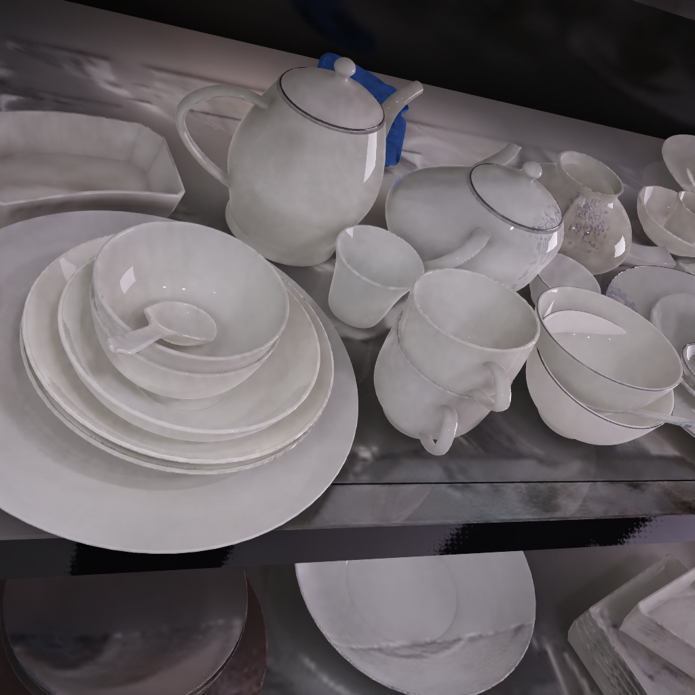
Prompt: Work out how far the spot at pixel (132, 626) is from the camera's viewpoint.
A. 1.092 m B. 0.650 m
Response: B

Prompt: Is the nested cup @ (475, 324) more in the foreground than the spot at pixel (313, 592)?
A. No B. Yes
Response: B

Prompt: Quick one: the white coffee pot @ (293, 180) or the spot at pixel (340, 618), which is farther out from the camera?
A. the white coffee pot @ (293, 180) B. the spot at pixel (340, 618)
Response: B

Prompt: What's the distance to the white round bowl @ (555, 396) from the camera position?
A. 0.334 m B. 1.007 m C. 1.749 m D. 0.580 m
Response: D

Prompt: please estimate depth for the white beaker @ (378, 265)
A. 0.648 m B. 0.388 m C. 1.081 m D. 1.805 m
Response: A

Prompt: Guess how far the spot at pixel (294, 473) is from the lens.
A. 0.485 m B. 0.997 m C. 0.235 m D. 0.114 m
Response: A

Prompt: How far is the spot at pixel (223, 324) from me, looking through this camera?
A. 0.899 m B. 0.501 m
Response: B

Prompt: Which of these is closer to the viewer: the spot at pixel (97, 275) or the spot at pixel (92, 689)?
A. the spot at pixel (92, 689) B. the spot at pixel (97, 275)
Response: B

